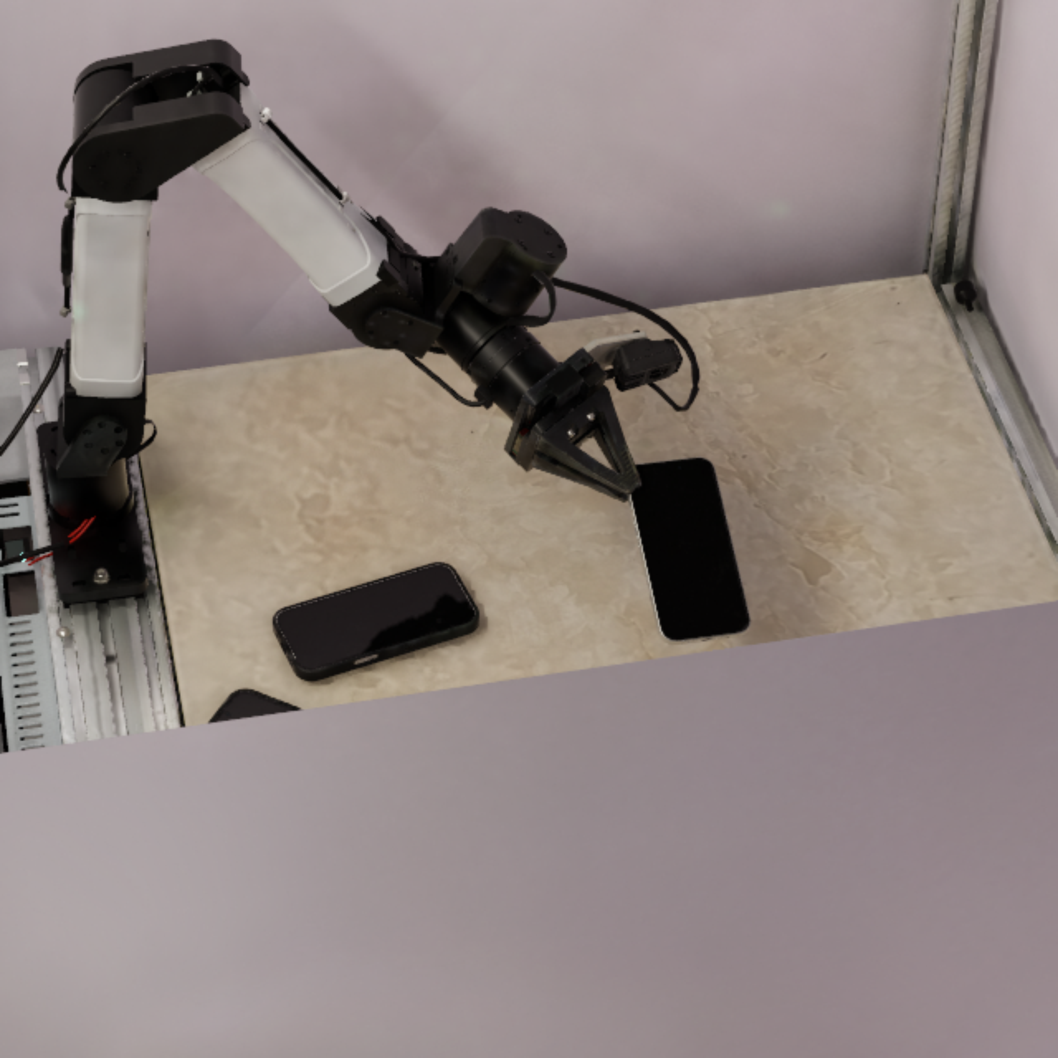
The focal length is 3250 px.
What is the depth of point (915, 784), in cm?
142.8
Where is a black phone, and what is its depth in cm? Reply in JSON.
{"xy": [693, 541], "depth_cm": 245.2}
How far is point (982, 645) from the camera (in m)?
1.37
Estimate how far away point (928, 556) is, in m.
2.59
